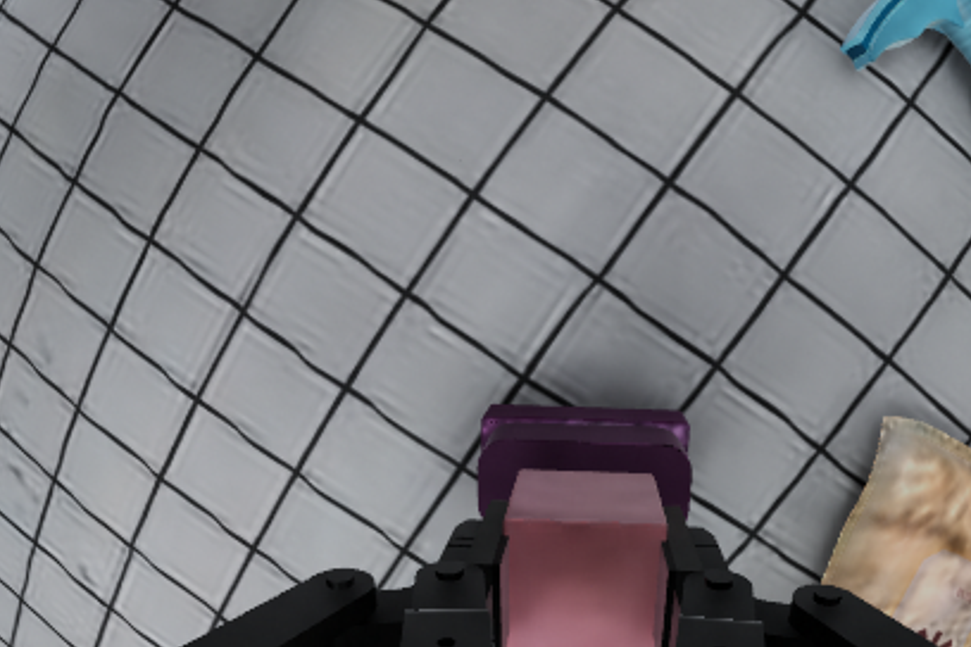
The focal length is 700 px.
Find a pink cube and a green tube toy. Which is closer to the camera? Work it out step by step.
Pink cube: pixel (608, 591), depth: about 14.0 cm
Green tube toy: pixel (898, 20), depth: about 17.5 cm
Comparison: 14.0 < 17.5
Closer to the camera: pink cube
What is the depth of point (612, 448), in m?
0.189
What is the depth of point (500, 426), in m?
0.205
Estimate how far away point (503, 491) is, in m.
0.192
